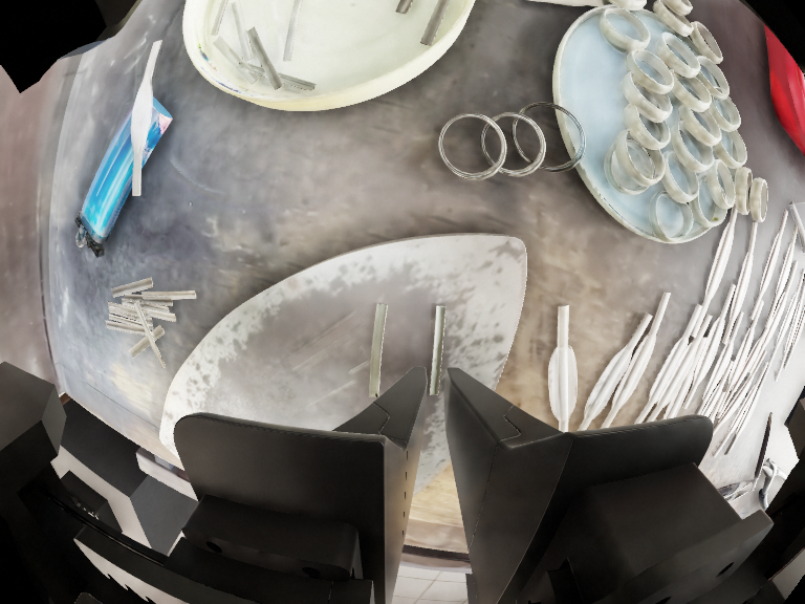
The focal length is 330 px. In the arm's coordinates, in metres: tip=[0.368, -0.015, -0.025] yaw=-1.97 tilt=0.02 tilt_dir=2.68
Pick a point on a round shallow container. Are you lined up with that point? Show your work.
Round shallow container: at (364, 46)
Going straight down, the gripper lands at: (433, 375)
Gap right in the image ≈ -0.028 m
Gap up in the image ≈ 0.112 m
Image right, in the arm's axes = (cos(yaw), sin(yaw)) = (cos(-1.97), sin(-1.97)) = (-0.389, -0.921)
Image up, in the arm's axes = (-sin(yaw), cos(yaw)) = (0.921, -0.389)
Move = gap right × image right + gap up × image up = -0.028 × (-0.389, -0.921) + 0.112 × (0.921, -0.389) = (0.114, -0.018) m
Target = tip + move = (0.368, -0.015) + (0.114, -0.018) = (0.482, -0.033) m
Length of the move = √(0.114² + (-0.018)²) = 0.115 m
Lined up (within 0.02 m)? 0.115 ≥ 0.02, so no
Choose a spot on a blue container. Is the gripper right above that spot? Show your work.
Blue container: at (99, 208)
Going straight down, the gripper lands at: (433, 375)
Gap right in the image ≈ -0.147 m
Gap up in the image ≈ 0.062 m
Image right, in the arm's axes = (cos(yaw), sin(yaw)) = (cos(-1.97), sin(-1.97)) = (-0.389, -0.921)
Image up, in the arm's axes = (-sin(yaw), cos(yaw)) = (0.921, -0.389)
Move = gap right × image right + gap up × image up = -0.147 × (-0.389, -0.921) + 0.062 × (0.921, -0.389) = (0.114, 0.111) m
Target = tip + move = (0.368, -0.015) + (0.114, 0.111) = (0.482, 0.096) m
Length of the move = √(0.114² + 0.111²) = 0.159 m
Lined up (within 0.02 m)? 0.159 ≥ 0.02, so no
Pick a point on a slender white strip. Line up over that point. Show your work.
Slender white strip: at (737, 295)
Going straight down, the gripper lands at: (433, 375)
Gap right in the image ≈ 0.154 m
Gap up in the image ≈ 0.034 m
Image right, in the arm's axes = (cos(yaw), sin(yaw)) = (cos(-1.97), sin(-1.97)) = (-0.389, -0.921)
Image up, in the arm's axes = (-sin(yaw), cos(yaw)) = (0.921, -0.389)
Move = gap right × image right + gap up × image up = 0.154 × (-0.389, -0.921) + 0.034 × (0.921, -0.389) = (-0.029, -0.155) m
Target = tip + move = (0.368, -0.015) + (-0.029, -0.155) = (0.339, -0.170) m
Length of the move = √((-0.029)² + (-0.155)²) = 0.158 m
Lined up already (within 0.02 m)? 0.158 ≥ 0.02, so no
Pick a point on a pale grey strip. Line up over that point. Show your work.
Pale grey strip: at (291, 25)
Going straight down, the gripper lands at: (433, 375)
Gap right in the image ≈ -0.054 m
Gap up in the image ≈ 0.124 m
Image right, in the arm's axes = (cos(yaw), sin(yaw)) = (cos(-1.97), sin(-1.97)) = (-0.389, -0.921)
Image up, in the arm's axes = (-sin(yaw), cos(yaw)) = (0.921, -0.389)
Move = gap right × image right + gap up × image up = -0.054 × (-0.389, -0.921) + 0.124 × (0.921, -0.389) = (0.135, 0.001) m
Target = tip + move = (0.368, -0.015) + (0.135, 0.001) = (0.503, -0.014) m
Length of the move = √(0.135² + 0.001²) = 0.135 m
Lined up already (within 0.02 m)? 0.135 ≥ 0.02, so no
